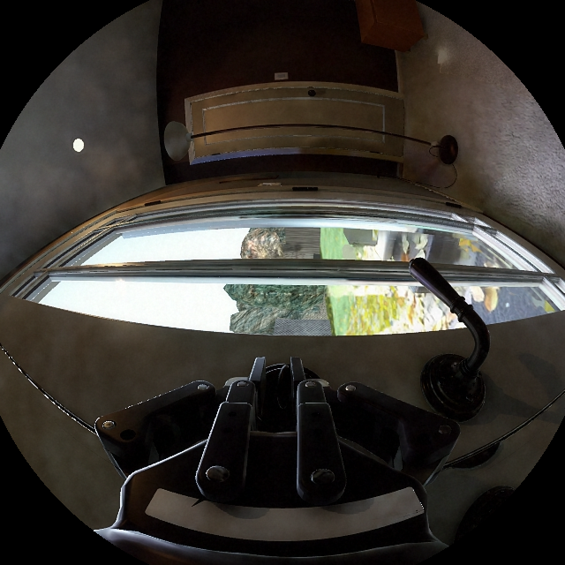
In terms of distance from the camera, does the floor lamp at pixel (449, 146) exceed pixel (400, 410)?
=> Yep.
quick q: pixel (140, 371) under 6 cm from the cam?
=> Nope.
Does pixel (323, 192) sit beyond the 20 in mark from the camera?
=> Yep.
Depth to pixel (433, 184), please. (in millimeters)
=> Roughly 1212 mm.
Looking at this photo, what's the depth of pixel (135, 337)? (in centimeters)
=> Roughly 18.5 cm.
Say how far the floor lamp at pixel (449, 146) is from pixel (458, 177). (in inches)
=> Roughly 8.3 in.
